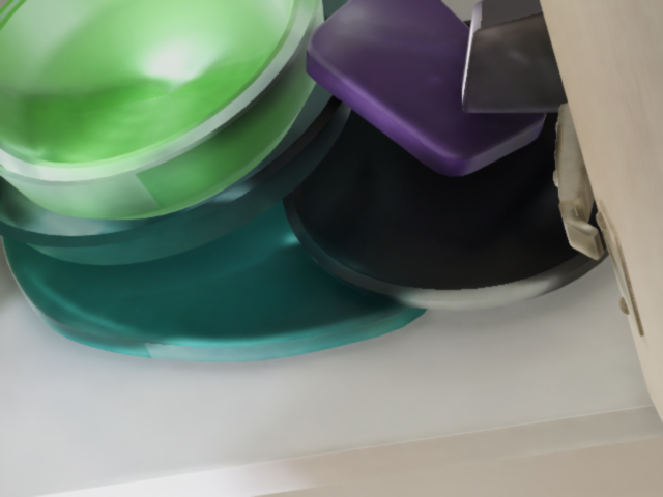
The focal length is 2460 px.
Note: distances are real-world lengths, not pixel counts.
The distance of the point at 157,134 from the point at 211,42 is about 6cm.
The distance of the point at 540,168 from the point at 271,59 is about 13cm.
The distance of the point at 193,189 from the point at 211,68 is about 9cm.
